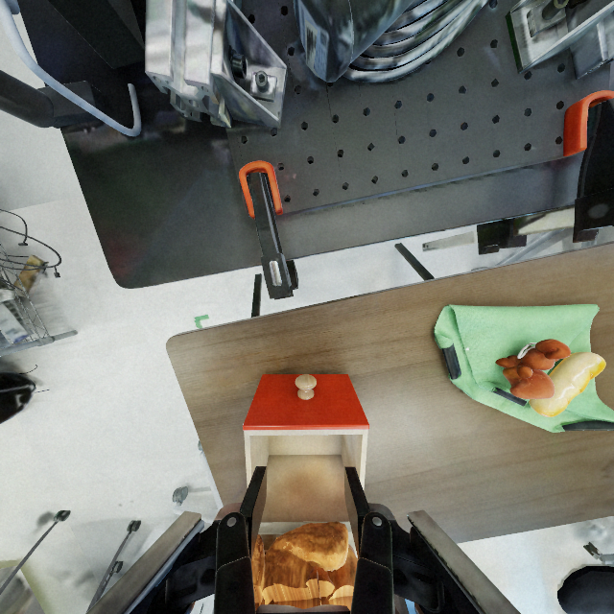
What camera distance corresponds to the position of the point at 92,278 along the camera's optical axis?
37.49 inches

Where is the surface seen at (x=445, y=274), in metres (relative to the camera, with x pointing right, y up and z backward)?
(0.662, 0.154, -0.966)

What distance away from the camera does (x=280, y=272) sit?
0.496ft

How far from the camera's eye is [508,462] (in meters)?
0.31

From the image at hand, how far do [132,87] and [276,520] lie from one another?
418 mm

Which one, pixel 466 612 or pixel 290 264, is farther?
pixel 290 264

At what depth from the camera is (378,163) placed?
16.8 centimetres

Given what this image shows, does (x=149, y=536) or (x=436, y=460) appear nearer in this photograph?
(x=436, y=460)

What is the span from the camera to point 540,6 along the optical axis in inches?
5.44

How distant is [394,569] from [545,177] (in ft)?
0.99

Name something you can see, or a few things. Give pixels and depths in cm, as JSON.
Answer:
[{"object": "reddish-brown plush toy", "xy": [528, 369], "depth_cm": 22.8}, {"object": "yellow bread roll", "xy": [578, 367], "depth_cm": 25.3}]

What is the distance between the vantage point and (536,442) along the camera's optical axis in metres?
0.30

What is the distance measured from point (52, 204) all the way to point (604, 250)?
5.508 ft

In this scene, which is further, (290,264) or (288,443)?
(288,443)

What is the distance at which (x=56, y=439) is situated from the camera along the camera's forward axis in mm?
1094

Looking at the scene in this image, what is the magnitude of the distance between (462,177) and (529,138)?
0.06 m

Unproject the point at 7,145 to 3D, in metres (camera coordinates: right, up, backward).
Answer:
(-1.269, 0.684, -0.856)

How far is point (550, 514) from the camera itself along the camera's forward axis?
0.33 m
